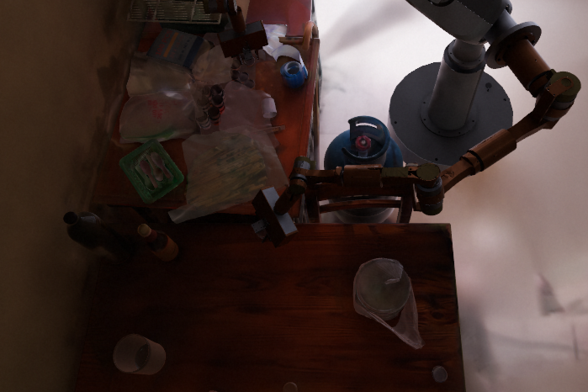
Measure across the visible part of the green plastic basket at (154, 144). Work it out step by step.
Real span ≈ 14.8 cm
Edges: (132, 184), (171, 158)
Apparent span = √((171 - 132)² + (184 - 158)²) = 47 px
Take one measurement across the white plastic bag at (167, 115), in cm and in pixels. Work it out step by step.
Real span ≈ 27.0 cm
Edges: (119, 123), (195, 111)
Apparent span = √((195 - 119)² + (123 - 111)²) = 77 px
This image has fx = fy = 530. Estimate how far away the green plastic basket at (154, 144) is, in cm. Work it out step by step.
Distance from the camera = focal length · real span / apparent span = 530 · 14.8 / 47 = 166.9 cm
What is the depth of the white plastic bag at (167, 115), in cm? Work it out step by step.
Distance from the camera = focal length · real span / apparent span = 530 · 27.0 / 77 = 185.8 cm
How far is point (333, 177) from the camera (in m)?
1.37
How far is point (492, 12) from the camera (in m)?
1.41
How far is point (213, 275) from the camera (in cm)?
171.9
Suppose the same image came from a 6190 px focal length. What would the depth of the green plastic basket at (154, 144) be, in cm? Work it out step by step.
Distance from the camera = focal length · real span / apparent span = 6190 · 14.8 / 47 = 1949.2 cm
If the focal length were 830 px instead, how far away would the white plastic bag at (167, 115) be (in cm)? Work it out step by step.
Distance from the camera = focal length · real span / apparent span = 830 · 27.0 / 77 = 291.0 cm
